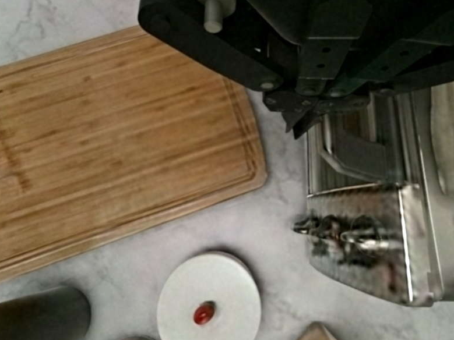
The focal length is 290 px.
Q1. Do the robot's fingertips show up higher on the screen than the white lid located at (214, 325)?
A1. Yes.

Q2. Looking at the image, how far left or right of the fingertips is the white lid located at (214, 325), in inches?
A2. The lateral move that lines the hand up with the white lid located at (214, 325) is 2.2 in to the left.

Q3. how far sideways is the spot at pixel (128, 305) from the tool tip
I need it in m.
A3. The left/right gap between the gripper fingers and the spot at pixel (128, 305) measures 0.170 m to the left.

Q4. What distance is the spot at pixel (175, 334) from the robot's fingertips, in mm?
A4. The spot at pixel (175, 334) sits 268 mm from the gripper's fingertips.

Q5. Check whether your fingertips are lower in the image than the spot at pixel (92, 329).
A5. No.

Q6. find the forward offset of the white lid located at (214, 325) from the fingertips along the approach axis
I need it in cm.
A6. Projected onto the approach axis, the distance from the fingertips to the white lid located at (214, 325) comes to 16.3 cm.

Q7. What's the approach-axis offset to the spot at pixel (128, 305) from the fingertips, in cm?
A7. The forward distance from the fingertips along the tool axis to the spot at pixel (128, 305) is 22.8 cm.

